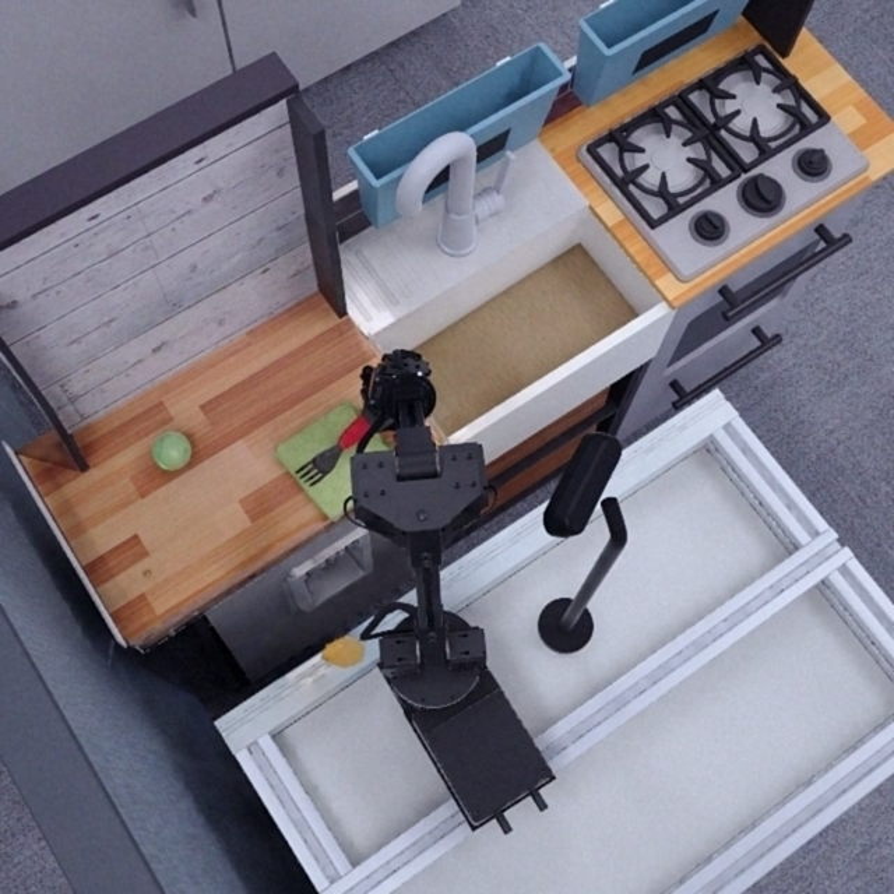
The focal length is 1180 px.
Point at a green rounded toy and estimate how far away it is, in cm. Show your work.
Pixel: (171, 447)
Edges: (158, 437), (185, 465)
Size in the image = √((185 − 158)² + (465 − 437)²) = 39 px
True size ≈ 4.1 cm
Depth = focal length × true size / size in the image = 1180 × 4.1 / 39 = 124.1 cm
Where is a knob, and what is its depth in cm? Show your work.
Pixel: (755, 193)
Edges: (742, 192), (781, 192)
Size in the image = 781 − 742 = 39 px
True size ≈ 4.7 cm
Depth = focal length × true size / size in the image = 1180 × 4.7 / 39 = 142.2 cm
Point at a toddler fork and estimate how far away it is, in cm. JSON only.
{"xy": [359, 423], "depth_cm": 129.0}
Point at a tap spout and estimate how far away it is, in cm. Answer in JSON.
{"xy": [453, 151], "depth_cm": 117.9}
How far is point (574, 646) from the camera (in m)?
1.27
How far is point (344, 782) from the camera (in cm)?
122.2
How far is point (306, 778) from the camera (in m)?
1.22
